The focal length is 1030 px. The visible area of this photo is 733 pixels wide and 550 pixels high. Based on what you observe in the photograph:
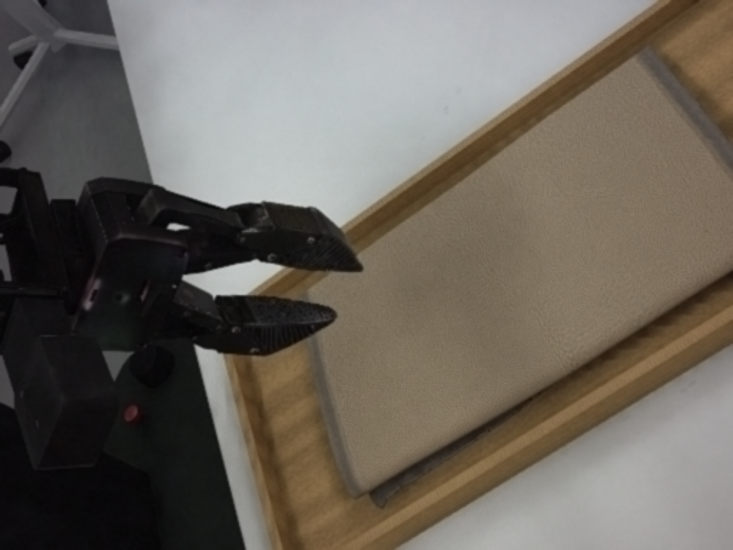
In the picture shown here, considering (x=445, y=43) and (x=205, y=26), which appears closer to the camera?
(x=445, y=43)

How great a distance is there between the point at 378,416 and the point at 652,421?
18.5cm

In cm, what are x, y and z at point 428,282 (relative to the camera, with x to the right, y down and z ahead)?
(4.6, 0.6, 75.5)

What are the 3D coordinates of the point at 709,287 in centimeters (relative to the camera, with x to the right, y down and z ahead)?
(21.7, 0.8, 65.3)

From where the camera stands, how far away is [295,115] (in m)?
0.983

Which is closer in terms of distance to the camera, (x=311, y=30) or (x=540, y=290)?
(x=540, y=290)

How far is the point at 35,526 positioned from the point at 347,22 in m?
0.763

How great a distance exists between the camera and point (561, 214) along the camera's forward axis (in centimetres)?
71.2

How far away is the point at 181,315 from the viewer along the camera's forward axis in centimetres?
59.0

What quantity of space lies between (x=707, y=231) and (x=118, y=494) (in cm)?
103.8

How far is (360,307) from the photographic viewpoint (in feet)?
2.577

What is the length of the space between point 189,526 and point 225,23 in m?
0.711

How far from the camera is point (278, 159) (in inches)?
38.00

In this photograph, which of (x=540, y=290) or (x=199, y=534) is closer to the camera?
(x=540, y=290)

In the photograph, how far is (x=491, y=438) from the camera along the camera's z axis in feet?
2.256

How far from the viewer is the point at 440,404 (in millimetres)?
692

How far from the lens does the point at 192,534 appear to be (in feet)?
4.719

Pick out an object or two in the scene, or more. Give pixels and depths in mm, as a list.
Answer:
- wooden tray (261, 477): 759 mm
- brown towel (493, 328): 699 mm
